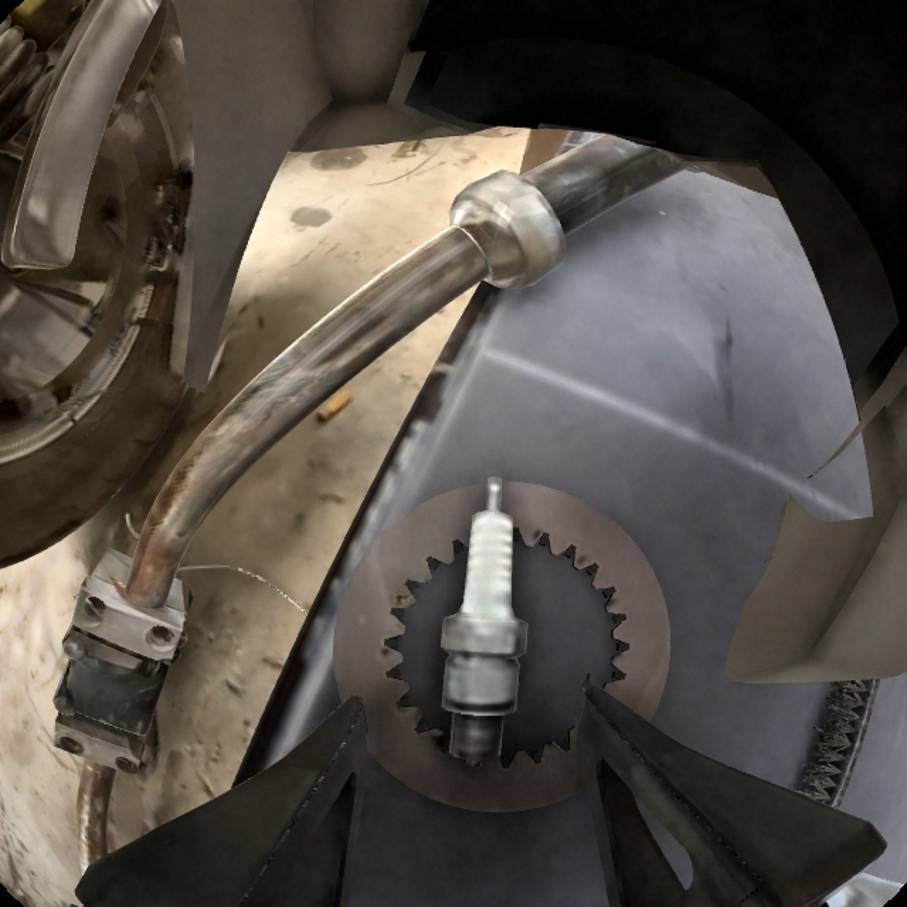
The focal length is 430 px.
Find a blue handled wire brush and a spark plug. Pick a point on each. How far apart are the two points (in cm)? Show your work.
Blue handled wire brush: at (856, 720), depth ≈ 8.5 cm
Spark plug: at (482, 682), depth ≈ 9.0 cm
Gap across the image ≈ 14.7 cm
Depth gap = 9.0 - 8.5 = 0.5 cm
Straight-line distance = √(gap across the image² + depth gap²) = √(14.7² + 0.5²) = 14.7 cm
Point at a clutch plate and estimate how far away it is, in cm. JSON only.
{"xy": [359, 622], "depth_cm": 10.8}
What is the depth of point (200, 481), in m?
0.135
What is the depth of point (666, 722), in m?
0.100
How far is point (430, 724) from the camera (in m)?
0.100
